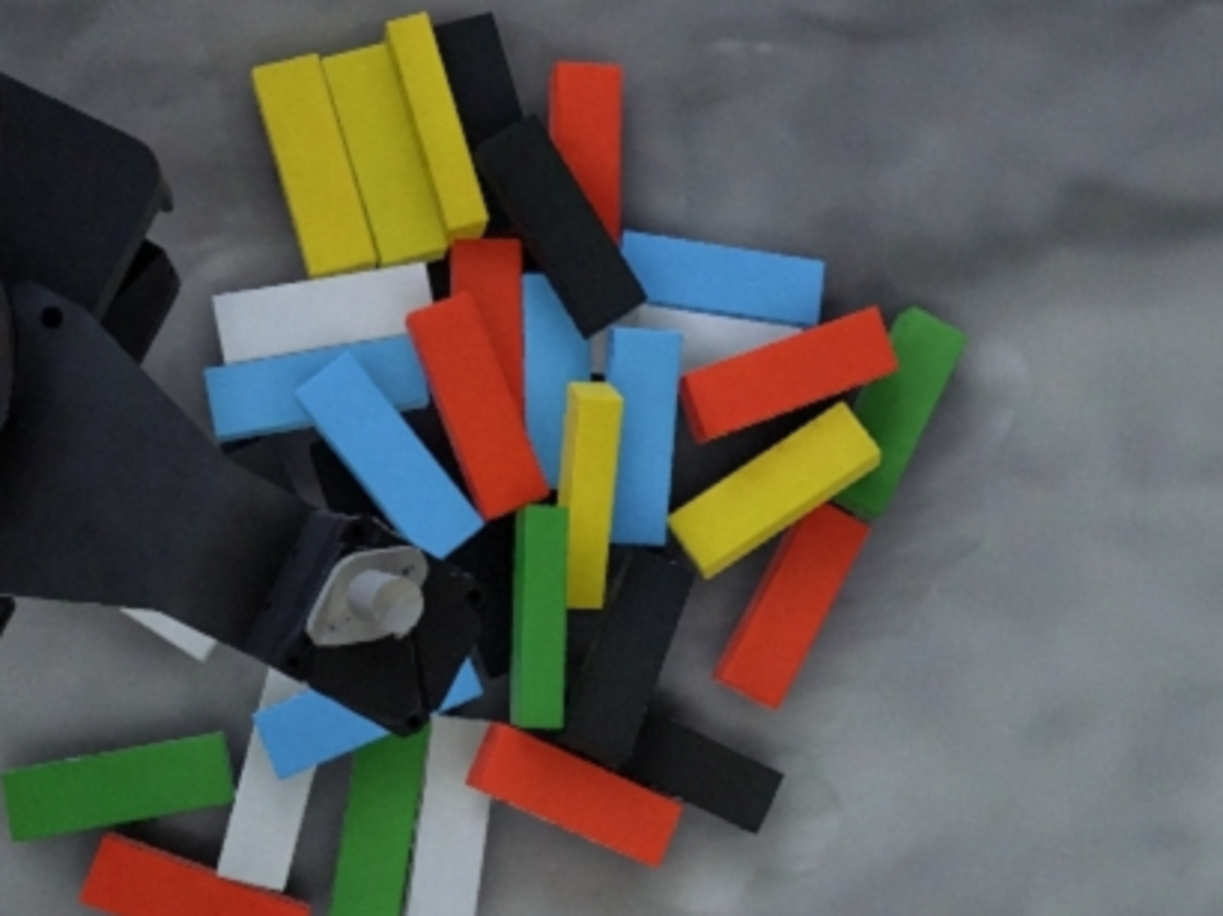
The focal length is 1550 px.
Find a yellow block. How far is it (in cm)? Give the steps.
Pixel: (586, 425)
Edges: (574, 608), (596, 382)
Span in pixels = √((596 − 574)² + (608 − 382)²) = 227 px
Actual span ≈ 5.3 cm
Distance = focal length × actual span / span in pixels = 1550 × 5.3 / 227 = 36.2 cm
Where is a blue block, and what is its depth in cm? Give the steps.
Pixel: (386, 466)
Edges: (319, 373), (456, 546)
Span in pixels = √((456 − 319)² + (546 − 373)²) = 221 px
Actual span ≈ 5.0 cm
Distance = focal length × actual span / span in pixels = 1550 × 5.0 / 221 = 35.1 cm
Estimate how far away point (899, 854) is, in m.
0.394
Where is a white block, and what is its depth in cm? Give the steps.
Pixel: (356, 308)
Edges: (217, 331), (432, 295)
Span in pixels = √((432 − 217)² + (331 − 295)²) = 218 px
Actual span ≈ 5.1 cm
Distance = focal length × actual span / span in pixels = 1550 × 5.1 / 218 = 36.3 cm
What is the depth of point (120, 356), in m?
0.232
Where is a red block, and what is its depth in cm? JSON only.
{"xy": [192, 902], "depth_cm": 36.0}
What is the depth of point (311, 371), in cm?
36.6
